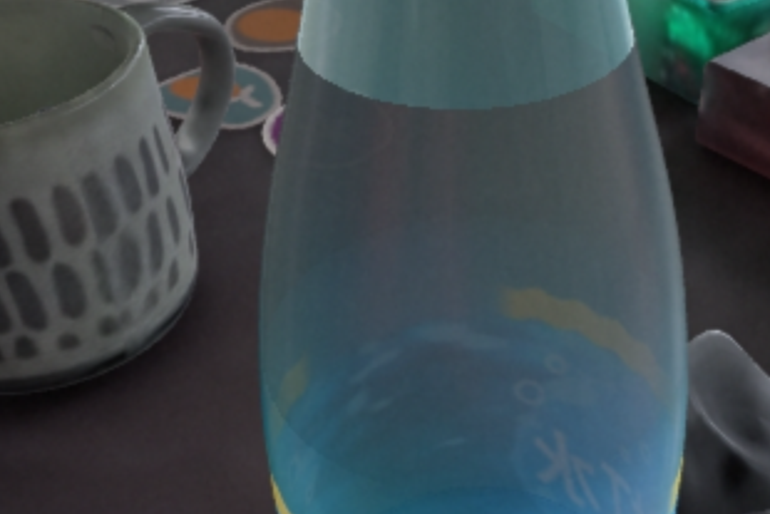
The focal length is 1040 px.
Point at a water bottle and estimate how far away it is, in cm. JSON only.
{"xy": [468, 239], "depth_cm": 11.7}
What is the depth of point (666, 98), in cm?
46.5
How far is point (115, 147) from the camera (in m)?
0.29
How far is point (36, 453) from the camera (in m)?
0.30
